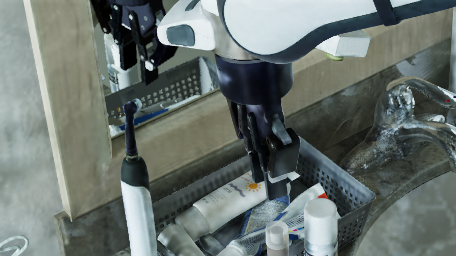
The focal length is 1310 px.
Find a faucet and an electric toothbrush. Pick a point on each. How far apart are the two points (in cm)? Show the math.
Faucet: at (429, 125), depth: about 150.7 cm
Electric toothbrush: at (139, 231), depth: about 135.1 cm
Gap across the image: about 34.0 cm
Depth gap = 150.7 - 135.1 = 15.6 cm
Distance = sqrt(gap across the image^2 + depth gap^2) = sqrt(34.0^2 + 15.6^2) = 37.4 cm
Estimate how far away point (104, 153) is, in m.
1.377
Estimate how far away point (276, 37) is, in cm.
109.1
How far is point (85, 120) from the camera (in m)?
1.338
